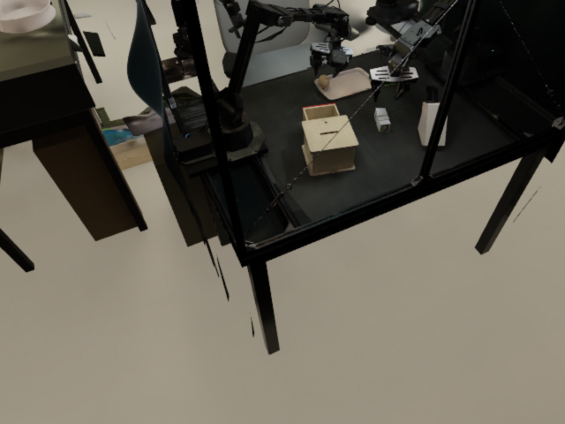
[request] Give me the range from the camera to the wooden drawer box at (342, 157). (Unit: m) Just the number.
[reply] 1.32
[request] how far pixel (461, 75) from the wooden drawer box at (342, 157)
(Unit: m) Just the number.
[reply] 0.67
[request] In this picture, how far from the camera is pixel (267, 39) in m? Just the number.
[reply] 1.26
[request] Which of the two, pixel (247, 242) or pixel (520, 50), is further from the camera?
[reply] pixel (520, 50)
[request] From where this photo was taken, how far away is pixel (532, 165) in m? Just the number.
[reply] 1.54
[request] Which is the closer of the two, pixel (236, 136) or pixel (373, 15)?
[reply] pixel (236, 136)
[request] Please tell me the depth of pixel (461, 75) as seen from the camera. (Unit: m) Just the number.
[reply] 1.59
